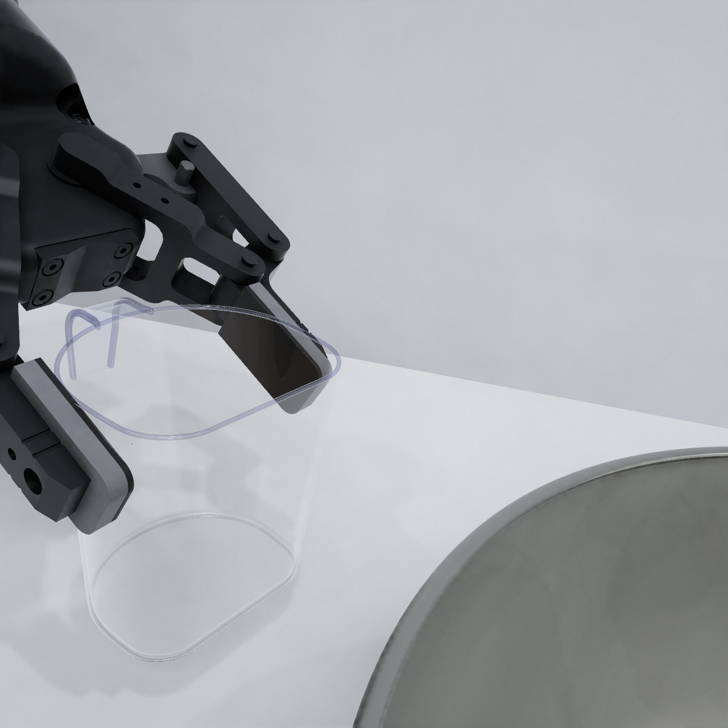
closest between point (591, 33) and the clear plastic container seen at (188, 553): the clear plastic container seen at (188, 553)
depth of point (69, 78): 22.1 centimeters
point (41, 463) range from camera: 15.5 centimeters
